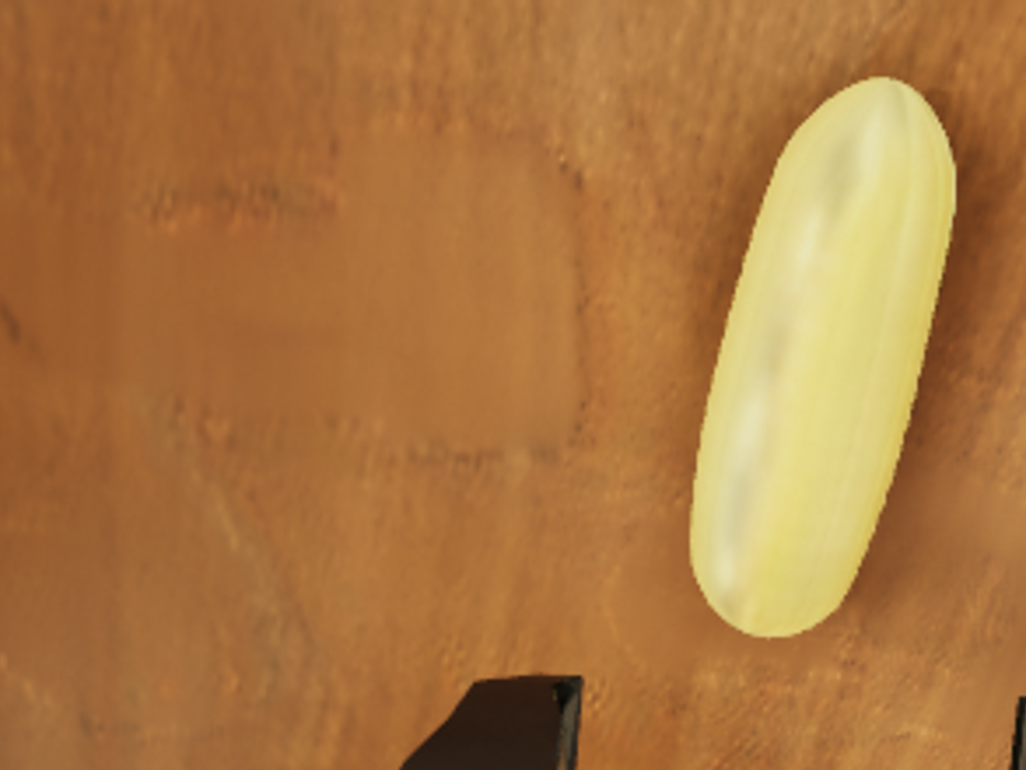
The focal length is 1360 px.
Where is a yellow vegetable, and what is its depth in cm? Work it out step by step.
Location: (800, 509)
Endpoints: (752, 632), (890, 81)
Size in the image = sqrt((890 - 752)**2 + (632 - 81)**2) = 568 px
Actual size ~ 8.7 cm
Distance from the camera = focal length * actual size / size in the image = 1360 * 8.7 / 568 = 20.8 cm
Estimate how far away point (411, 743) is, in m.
0.268
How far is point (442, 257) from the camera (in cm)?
22.0
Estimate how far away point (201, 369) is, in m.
0.231
